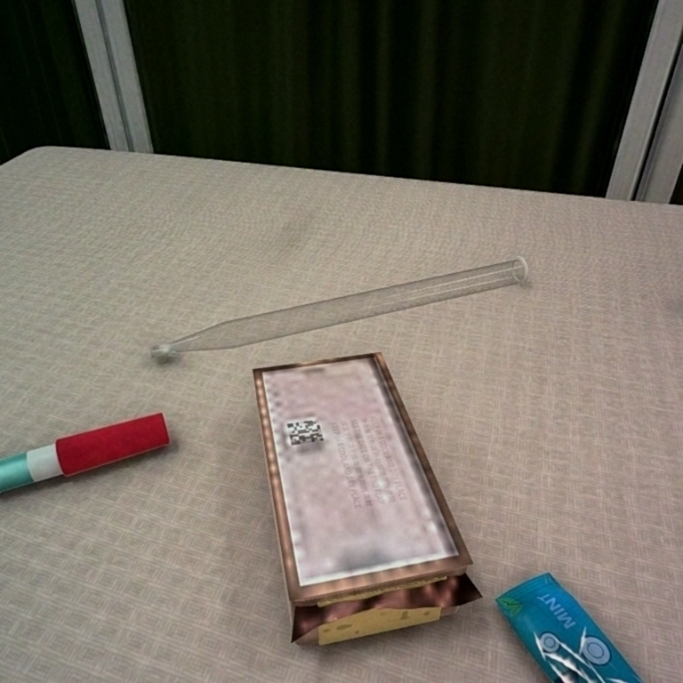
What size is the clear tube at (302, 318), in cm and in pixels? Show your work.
Physical size ~ 22.2 cm
Endpoints: (150, 352), (528, 268)
Size in pixels = sqrt((528 - 150)**2 + (352 - 268)**2) = 387 px
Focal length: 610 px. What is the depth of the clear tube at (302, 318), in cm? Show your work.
Depth = focal length * physical size / size in pixels = 610 * 22.2 / 387 = 35.0 cm
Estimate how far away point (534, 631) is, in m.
0.194
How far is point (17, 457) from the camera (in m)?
0.244
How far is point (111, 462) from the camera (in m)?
0.255
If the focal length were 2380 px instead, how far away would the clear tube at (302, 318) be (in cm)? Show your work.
Depth = focal length * physical size / size in pixels = 2380 * 22.2 / 387 = 136.5 cm
